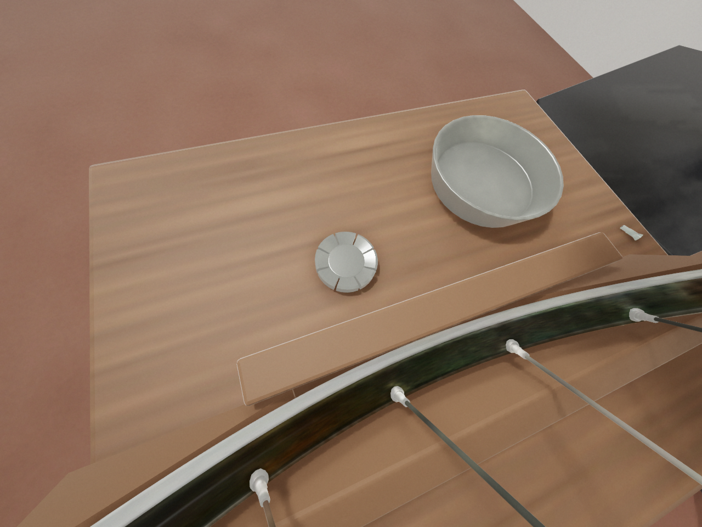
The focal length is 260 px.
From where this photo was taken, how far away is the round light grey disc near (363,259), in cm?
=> Roughly 17.1cm
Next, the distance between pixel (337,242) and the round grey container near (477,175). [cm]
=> Roughly 13.0cm
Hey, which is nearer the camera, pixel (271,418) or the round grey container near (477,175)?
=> Pixel (271,418)
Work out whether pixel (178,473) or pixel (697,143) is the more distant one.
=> Pixel (697,143)
